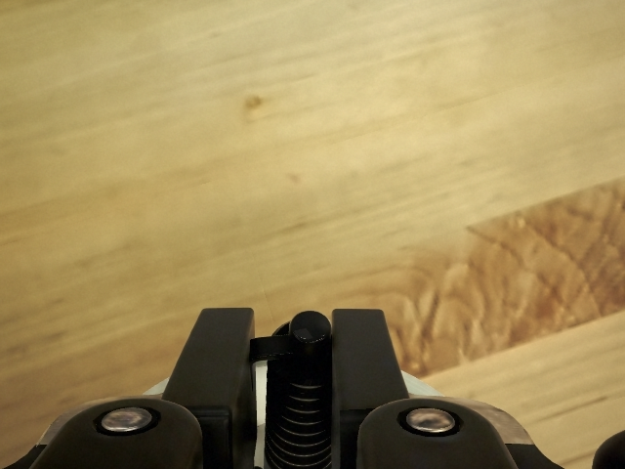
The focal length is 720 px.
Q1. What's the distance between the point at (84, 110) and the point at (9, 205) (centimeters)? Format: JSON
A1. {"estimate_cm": 4.2}

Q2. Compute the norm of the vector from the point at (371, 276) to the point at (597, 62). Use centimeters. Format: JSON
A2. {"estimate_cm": 11.3}

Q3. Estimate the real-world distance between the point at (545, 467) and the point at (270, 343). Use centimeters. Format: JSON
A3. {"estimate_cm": 4.1}

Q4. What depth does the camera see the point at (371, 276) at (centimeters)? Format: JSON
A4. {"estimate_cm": 23.9}

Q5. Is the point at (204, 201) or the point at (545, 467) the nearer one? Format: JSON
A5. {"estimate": "point at (545, 467)"}

